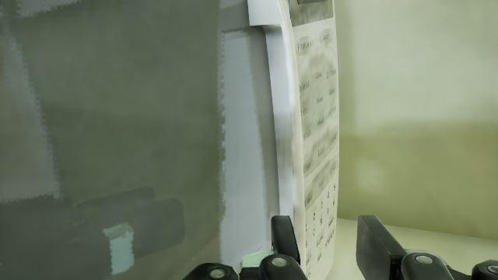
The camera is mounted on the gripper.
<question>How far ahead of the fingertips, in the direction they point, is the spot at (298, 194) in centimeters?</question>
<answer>2.7</answer>
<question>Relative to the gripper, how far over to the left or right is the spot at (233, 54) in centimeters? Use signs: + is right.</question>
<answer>-3.6</answer>
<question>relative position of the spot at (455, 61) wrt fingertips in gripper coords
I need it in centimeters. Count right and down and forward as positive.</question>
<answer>+16.3, -7.0, +22.0</answer>
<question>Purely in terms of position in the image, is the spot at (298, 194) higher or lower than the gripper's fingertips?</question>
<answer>higher</answer>
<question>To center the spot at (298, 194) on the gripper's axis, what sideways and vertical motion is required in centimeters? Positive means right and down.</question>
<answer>-0.6, -0.9</answer>
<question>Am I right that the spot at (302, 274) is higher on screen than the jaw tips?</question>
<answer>no</answer>
